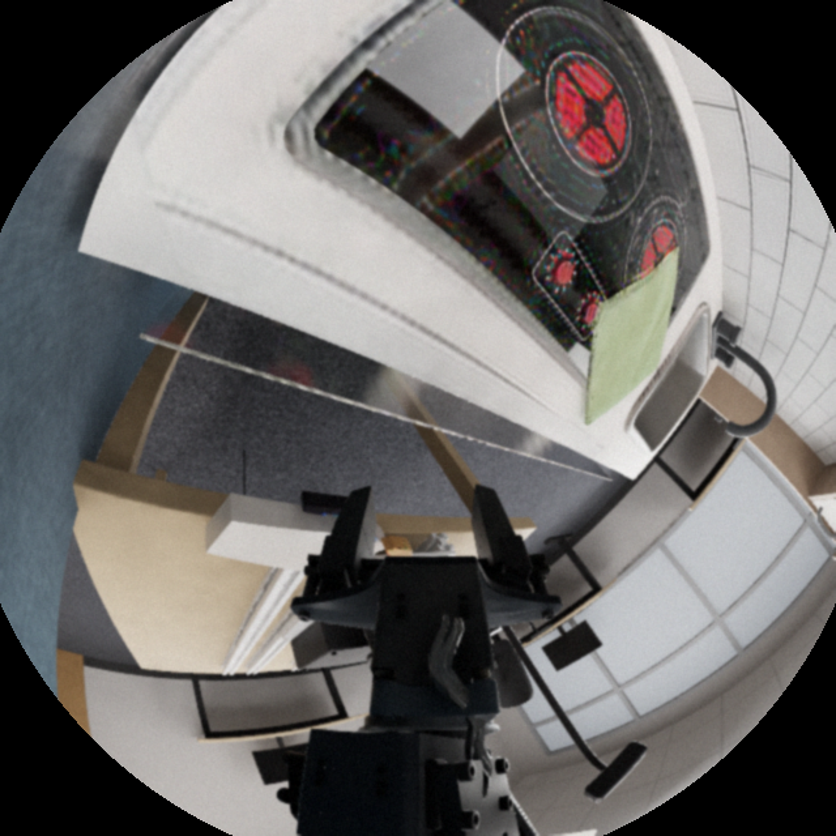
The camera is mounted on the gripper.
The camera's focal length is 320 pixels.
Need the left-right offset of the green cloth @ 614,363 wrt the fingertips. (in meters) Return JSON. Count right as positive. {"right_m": 0.131}
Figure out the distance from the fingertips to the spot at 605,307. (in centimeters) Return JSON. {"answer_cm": 14.7}
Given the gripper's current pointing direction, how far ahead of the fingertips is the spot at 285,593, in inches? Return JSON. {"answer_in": 0.3}
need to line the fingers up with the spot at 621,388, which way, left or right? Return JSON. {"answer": "right"}
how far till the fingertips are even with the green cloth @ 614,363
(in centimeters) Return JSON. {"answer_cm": 6.1}
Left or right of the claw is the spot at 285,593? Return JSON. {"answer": "left"}
